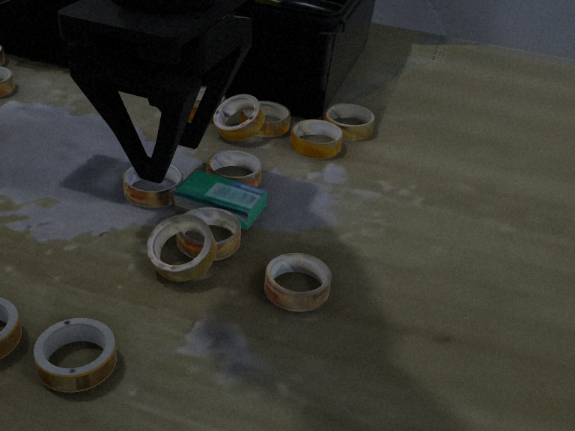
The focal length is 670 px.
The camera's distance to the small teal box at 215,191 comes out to 16 in.
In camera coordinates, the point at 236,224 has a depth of 15 in.
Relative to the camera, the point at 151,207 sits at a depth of 16 in.
